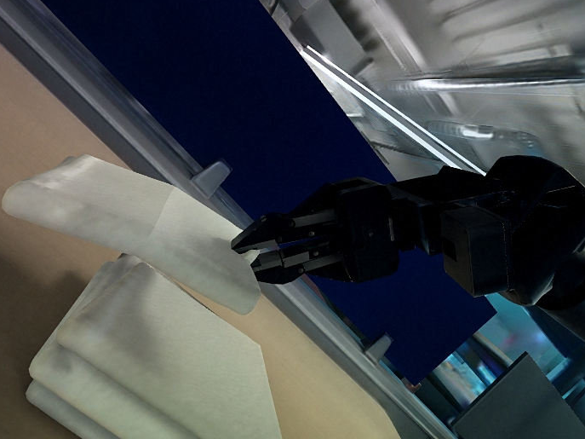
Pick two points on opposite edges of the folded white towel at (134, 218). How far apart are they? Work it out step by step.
Physical span ≈ 14.8 cm
Opposite edges: (34, 175), (251, 269)
Span in pixels = √((251 - 34)² + (269 - 175)²) = 236 px
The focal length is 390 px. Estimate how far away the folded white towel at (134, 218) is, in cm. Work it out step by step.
Depth = focal length · physical span / span in pixels = 390 · 14.8 / 236 = 24.5 cm
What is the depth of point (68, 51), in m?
0.69
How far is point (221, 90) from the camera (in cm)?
77.5
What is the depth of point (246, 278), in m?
0.27
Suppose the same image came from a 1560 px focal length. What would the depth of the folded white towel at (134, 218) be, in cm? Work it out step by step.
Depth = focal length · physical span / span in pixels = 1560 · 14.8 / 236 = 97.8 cm
